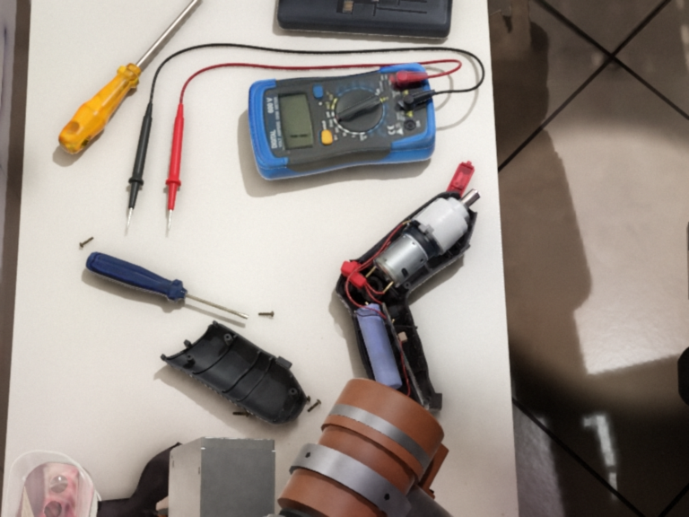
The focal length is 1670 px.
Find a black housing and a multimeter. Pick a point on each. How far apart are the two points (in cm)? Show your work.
Black housing: pixel (210, 364), depth ≈ 127.3 cm
Multimeter: pixel (388, 100), depth ≈ 132.0 cm
Difference across the image ≈ 24.7 cm
Depth difference = 132.0 - 127.3 = 4.7 cm
Straight-line distance = √(difference across the image² + depth difference²) = √(24.7² + 4.7²) = 25.1 cm
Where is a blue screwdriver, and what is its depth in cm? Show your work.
Pixel: (116, 267)
Edges: (86, 259), (248, 316)
Size in pixels = √((248 - 86)² + (316 - 259)²) = 172 px
Real size ≈ 13.5 cm
Depth = focal length · real size / size in pixels = 1670 · 13.5 / 172 = 131.1 cm
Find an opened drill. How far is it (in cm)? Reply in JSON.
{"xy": [389, 341], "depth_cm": 127.5}
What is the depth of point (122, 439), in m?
1.260
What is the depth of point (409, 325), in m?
1.264
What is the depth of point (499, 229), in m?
1.309
